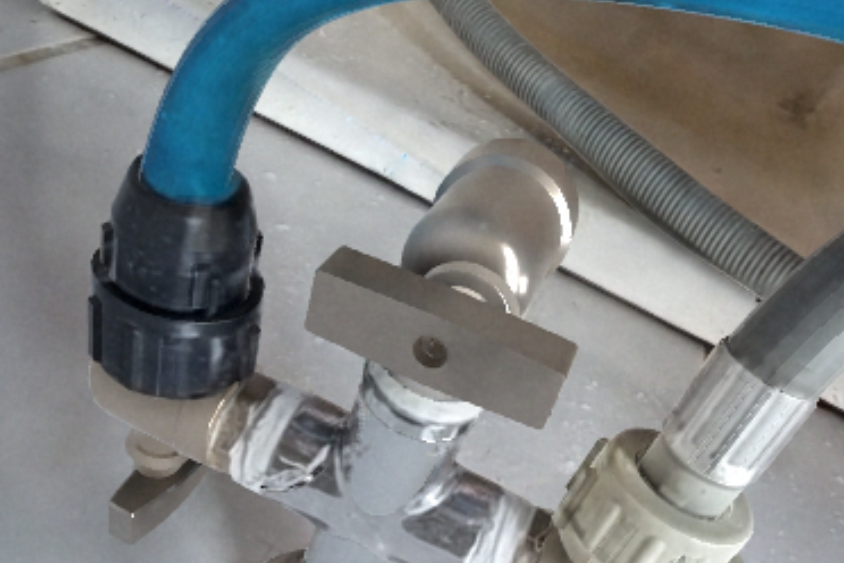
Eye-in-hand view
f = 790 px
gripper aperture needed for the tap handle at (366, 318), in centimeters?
1.4 cm.
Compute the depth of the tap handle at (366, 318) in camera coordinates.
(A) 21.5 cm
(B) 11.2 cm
B
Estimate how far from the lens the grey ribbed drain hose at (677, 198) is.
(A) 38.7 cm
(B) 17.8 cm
A
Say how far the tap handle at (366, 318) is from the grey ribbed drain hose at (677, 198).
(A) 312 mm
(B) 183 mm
A
